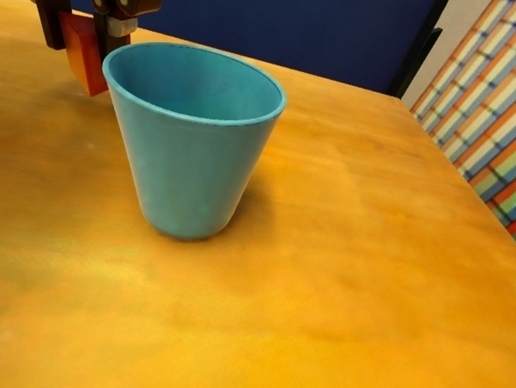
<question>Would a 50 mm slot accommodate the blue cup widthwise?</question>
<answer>no</answer>
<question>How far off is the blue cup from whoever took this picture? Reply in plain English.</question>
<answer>Approximately 109 mm.</answer>
